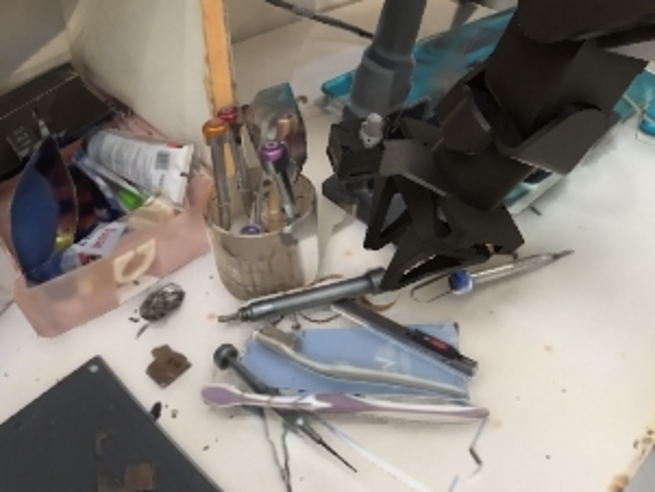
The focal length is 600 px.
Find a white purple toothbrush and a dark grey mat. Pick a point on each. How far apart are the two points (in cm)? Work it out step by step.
White purple toothbrush: at (447, 414), depth ≈ 37.5 cm
Dark grey mat: at (27, 477), depth ≈ 32.3 cm
Gap in the image plane ≈ 27.9 cm
Depth gap = 37.5 - 32.3 = 5.2 cm
Distance = √(gap in the image plane² + depth gap²) = √(27.9² + 5.2²) = 28.4 cm
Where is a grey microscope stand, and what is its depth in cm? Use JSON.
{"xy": [377, 96], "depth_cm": 43.7}
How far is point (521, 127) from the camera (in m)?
0.331
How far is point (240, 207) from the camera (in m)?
0.473
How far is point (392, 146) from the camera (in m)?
0.351
